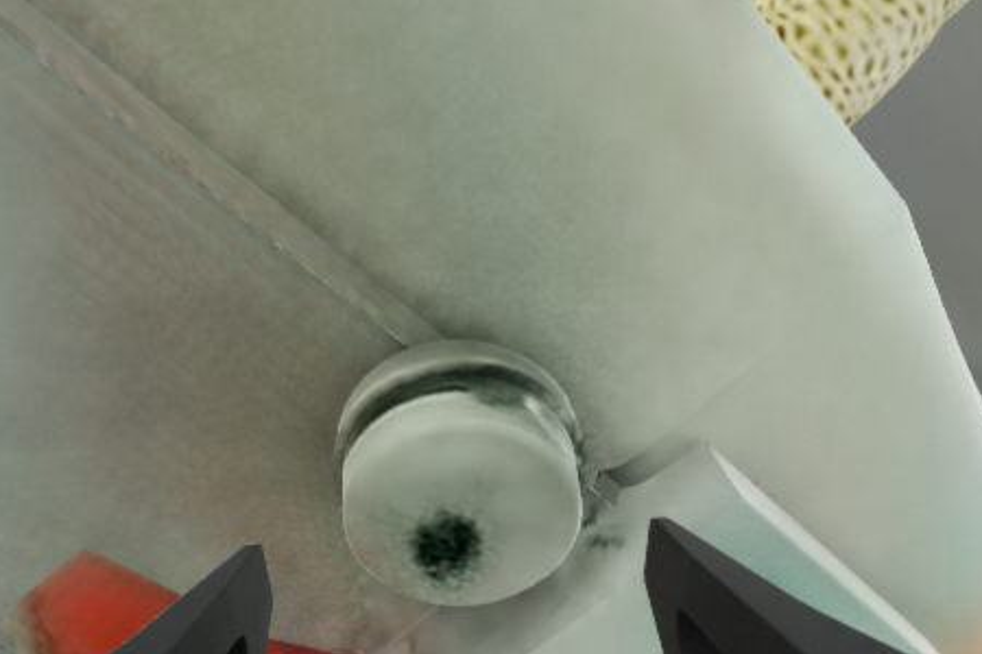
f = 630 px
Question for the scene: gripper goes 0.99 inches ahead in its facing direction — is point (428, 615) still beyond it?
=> Yes
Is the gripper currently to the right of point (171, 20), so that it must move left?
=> Yes
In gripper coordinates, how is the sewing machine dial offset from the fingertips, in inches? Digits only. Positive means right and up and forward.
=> [0.3, 0.4, 0.3]
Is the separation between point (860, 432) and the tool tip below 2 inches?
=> No
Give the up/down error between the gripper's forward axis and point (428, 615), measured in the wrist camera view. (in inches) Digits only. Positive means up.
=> -2.7
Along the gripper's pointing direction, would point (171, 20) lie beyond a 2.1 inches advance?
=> No
